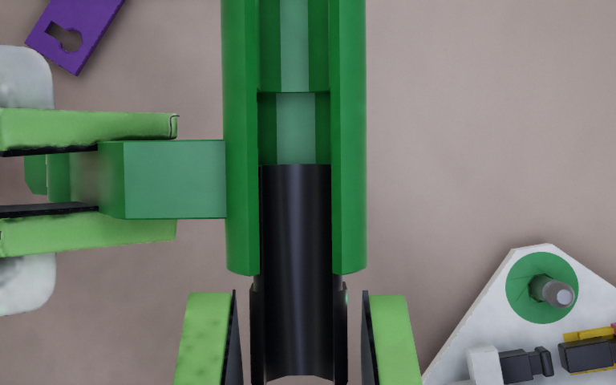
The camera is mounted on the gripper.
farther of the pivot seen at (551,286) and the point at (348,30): pivot seen at (551,286)
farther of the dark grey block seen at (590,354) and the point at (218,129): point at (218,129)
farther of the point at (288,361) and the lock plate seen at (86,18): lock plate seen at (86,18)
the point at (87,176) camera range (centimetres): 14.9
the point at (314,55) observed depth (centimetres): 13.4
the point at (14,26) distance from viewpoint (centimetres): 35.2
